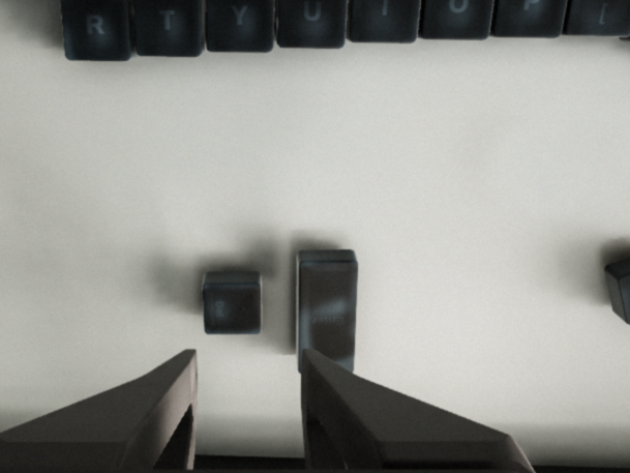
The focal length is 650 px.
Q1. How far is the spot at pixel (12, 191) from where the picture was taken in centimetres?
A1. 16.6

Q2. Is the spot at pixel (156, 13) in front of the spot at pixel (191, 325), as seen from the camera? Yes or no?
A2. Yes.

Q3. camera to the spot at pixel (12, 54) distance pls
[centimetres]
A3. 15.4

